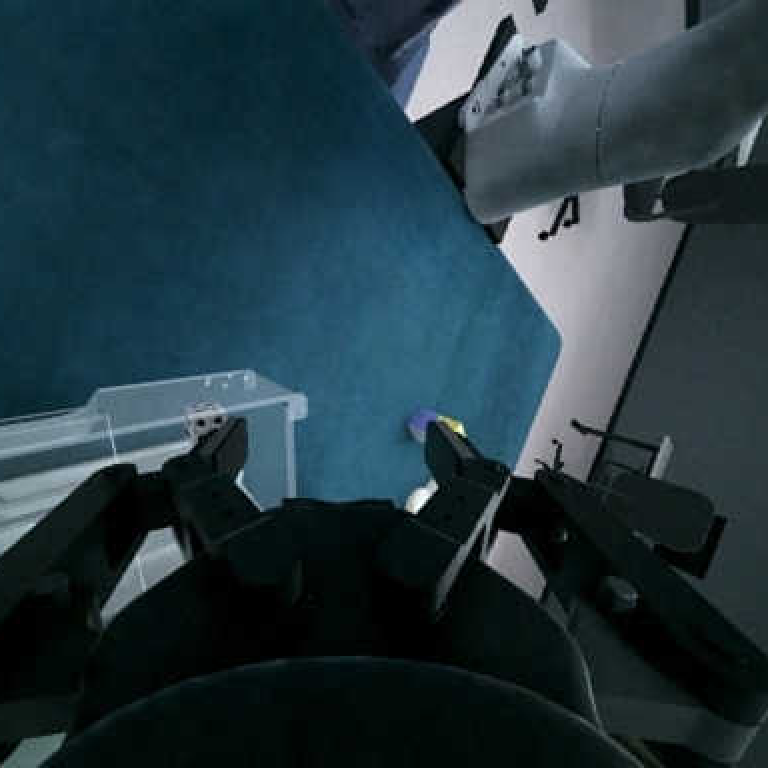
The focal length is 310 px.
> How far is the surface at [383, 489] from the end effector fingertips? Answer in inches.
Something like 13.9 in.
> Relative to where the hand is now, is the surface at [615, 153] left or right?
I'd say right.
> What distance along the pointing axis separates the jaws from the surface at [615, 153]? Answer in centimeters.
Roughly 21.3 cm ahead of the tips.
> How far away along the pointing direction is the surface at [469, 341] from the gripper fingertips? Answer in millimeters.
374 mm in the pointing direction.
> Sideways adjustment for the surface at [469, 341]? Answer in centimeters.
Roughly 22.4 cm right.
